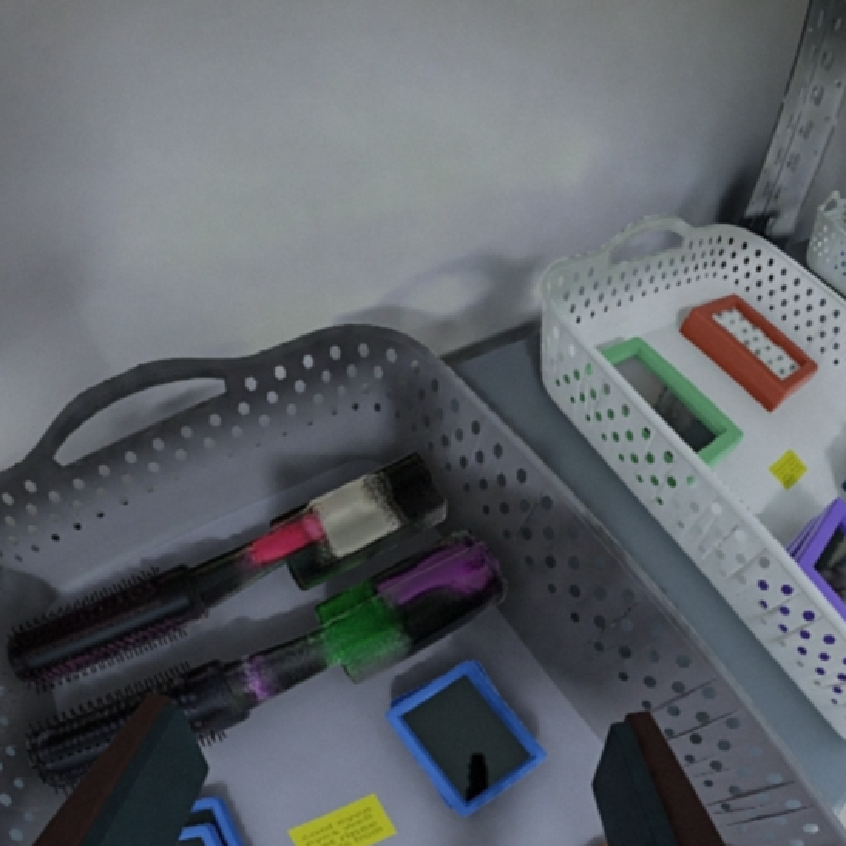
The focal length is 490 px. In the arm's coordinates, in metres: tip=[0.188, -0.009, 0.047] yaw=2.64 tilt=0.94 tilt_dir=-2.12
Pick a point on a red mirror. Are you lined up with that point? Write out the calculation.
Red mirror: pixel (729, 369)
Spot straight below the gripper: (404, 743)
Gap right in the picture ≈ 0.229 m
Gap up in the picture ≈ 0.228 m
Picture right, in the arm's axes = (cos(yaw), sin(yaw)) = (cos(2.64), sin(2.64)) = (-0.877, 0.481)
Picture up, in the arm's axes = (-sin(yaw), cos(yaw)) = (-0.481, -0.877)
Move = gap right × picture right + gap up × picture up = 0.229 × (-0.877, 0.481) + 0.228 × (-0.481, -0.877) = (-0.311, -0.090) m
Target = tip + move = (0.188, -0.009) + (-0.311, -0.090) = (-0.123, -0.099) m
Distance to move = √((-0.311)² + (-0.090)²) = 0.324 m
Lined up (within 0.02 m)? 0.324 ≥ 0.02, so no
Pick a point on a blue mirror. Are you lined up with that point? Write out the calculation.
Blue mirror: pixel (476, 751)
Spot straight below the gripper: (404, 743)
Gap right in the picture ≈ 0.028 m
Gap up in the picture ≈ -0.003 m
Picture right, in the arm's axes = (cos(yaw), sin(yaw)) = (cos(2.64), sin(2.64)) = (-0.877, 0.481)
Picture up, in the arm's axes = (-sin(yaw), cos(yaw)) = (-0.481, -0.877)
Move = gap right × picture right + gap up × picture up = 0.028 × (-0.877, 0.481) + (-0.003) × (-0.481, -0.877) = (-0.023, 0.016) m
Target = tip + move = (0.188, -0.009) + (-0.023, 0.016) = (0.165, 0.007) m
Distance to move = √((-0.023)² + 0.016²) = 0.028 m
Lined up (within 0.02 m)? 0.028 ≥ 0.02, so no
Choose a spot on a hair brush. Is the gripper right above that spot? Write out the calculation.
Hair brush: pixel (147, 616)
Spot straight below the gripper: (404, 743)
Gap right in the picture ≈ -0.111 m
Gap up in the picture ≈ 0.038 m
Picture right, in the arm's axes = (cos(yaw), sin(yaw)) = (cos(2.64), sin(2.64)) = (-0.877, 0.481)
Picture up, in the arm's axes = (-sin(yaw), cos(yaw)) = (-0.481, -0.877)
Move = gap right × picture right + gap up × picture up = -0.111 × (-0.877, 0.481) + 0.038 × (-0.481, -0.877) = (0.079, -0.087) m
Target = tip + move = (0.188, -0.009) + (0.079, -0.087) = (0.267, -0.096) m
Distance to move = √(0.079² + (-0.087)²) = 0.118 m
Lined up (within 0.02 m)? 0.118 ≥ 0.02, so no
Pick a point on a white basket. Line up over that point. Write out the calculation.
White basket: pixel (828, 417)
Spot straight below the gripper: (404, 743)
Gap right in the picture ≈ 0.320 m
Gap up in the picture ≈ 0.190 m
Picture right, in the arm's axes = (cos(yaw), sin(yaw)) = (cos(2.64), sin(2.64)) = (-0.877, 0.481)
Picture up, in the arm's axes = (-sin(yaw), cos(yaw)) = (-0.481, -0.877)
Move = gap right × picture right + gap up × picture up = 0.320 × (-0.877, 0.481) + 0.190 × (-0.481, -0.877) = (-0.372, -0.013) m
Target = tip + move = (0.188, -0.009) + (-0.372, -0.013) = (-0.184, -0.022) m
Distance to move = √((-0.372)² + (-0.013)²) = 0.372 m
Lined up to begin with (within 0.02 m)? 0.372 ≥ 0.02, so no
